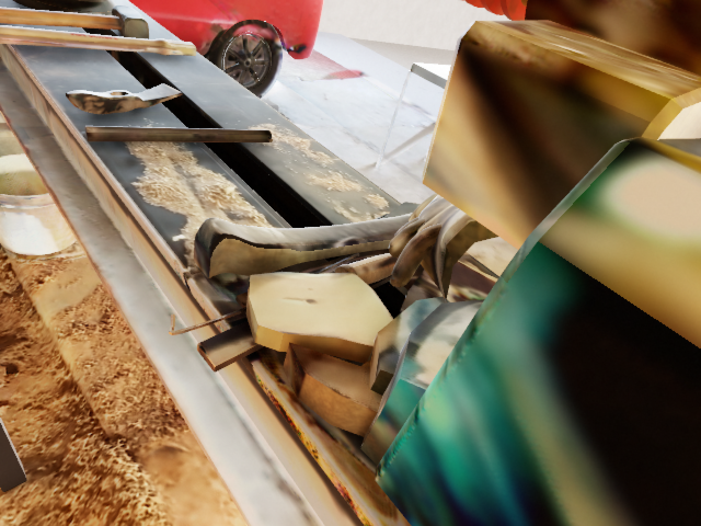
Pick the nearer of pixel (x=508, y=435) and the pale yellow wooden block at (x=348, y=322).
Pixel (x=508, y=435).
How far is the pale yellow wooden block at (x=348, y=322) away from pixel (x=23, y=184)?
Approximately 1489mm.
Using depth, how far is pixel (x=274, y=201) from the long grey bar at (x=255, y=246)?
Approximately 350mm.
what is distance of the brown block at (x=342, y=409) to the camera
Approximately 298mm.
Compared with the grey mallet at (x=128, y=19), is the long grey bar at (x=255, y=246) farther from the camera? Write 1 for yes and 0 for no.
0
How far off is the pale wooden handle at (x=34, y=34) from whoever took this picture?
Approximately 697mm.
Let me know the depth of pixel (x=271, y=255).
Approximately 408mm.
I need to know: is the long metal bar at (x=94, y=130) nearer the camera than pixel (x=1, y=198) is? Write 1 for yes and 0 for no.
1
